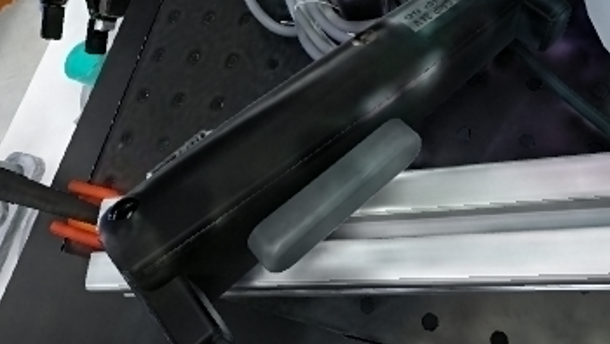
depth at the black cylinder at (277, 161): 16.1cm.
sensor-to-spot at pixel (253, 131) distance: 16.7cm.
closer: the spot at pixel (264, 121) or the spot at pixel (117, 37): The spot at pixel (264, 121).
